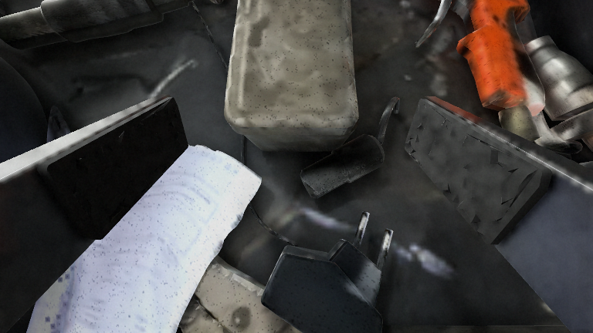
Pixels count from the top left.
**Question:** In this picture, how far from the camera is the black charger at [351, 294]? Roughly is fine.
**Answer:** 11 centimeters

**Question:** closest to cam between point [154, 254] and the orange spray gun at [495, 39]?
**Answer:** point [154, 254]

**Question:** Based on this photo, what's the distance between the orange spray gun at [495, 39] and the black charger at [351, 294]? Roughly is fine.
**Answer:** 21 centimeters

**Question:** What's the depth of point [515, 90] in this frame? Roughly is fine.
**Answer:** 15 centimeters

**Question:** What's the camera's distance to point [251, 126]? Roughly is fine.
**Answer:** 11 centimeters

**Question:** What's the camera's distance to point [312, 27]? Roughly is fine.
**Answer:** 12 centimeters

